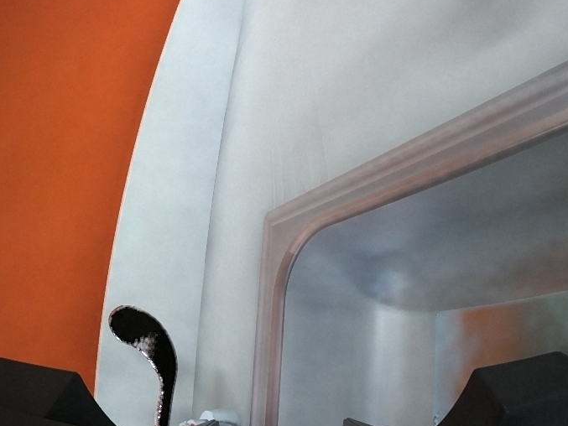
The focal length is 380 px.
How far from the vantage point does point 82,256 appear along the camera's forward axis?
0.35 meters

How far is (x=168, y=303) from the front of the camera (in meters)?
0.37

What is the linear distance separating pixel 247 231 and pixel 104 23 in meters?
0.35

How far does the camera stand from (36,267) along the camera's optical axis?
0.32m

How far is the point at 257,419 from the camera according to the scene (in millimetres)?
249

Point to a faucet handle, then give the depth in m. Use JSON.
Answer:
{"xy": [131, 323], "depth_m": 0.245}

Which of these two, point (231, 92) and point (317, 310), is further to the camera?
point (231, 92)

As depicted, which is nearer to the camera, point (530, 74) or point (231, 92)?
point (530, 74)

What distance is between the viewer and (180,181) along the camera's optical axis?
1.371ft

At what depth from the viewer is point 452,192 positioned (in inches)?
7.34

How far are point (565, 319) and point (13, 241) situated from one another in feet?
1.53

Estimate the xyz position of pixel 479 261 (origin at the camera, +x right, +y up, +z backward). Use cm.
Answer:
(14.1, -3.6, -24.9)

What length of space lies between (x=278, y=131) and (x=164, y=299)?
0.672 ft

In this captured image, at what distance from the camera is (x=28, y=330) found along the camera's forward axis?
0.30 metres

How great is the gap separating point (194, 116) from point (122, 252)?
0.624 ft

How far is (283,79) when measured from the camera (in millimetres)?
355

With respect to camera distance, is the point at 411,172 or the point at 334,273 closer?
the point at 411,172

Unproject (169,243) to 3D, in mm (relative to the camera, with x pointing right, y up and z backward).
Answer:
(-122, -33, -391)
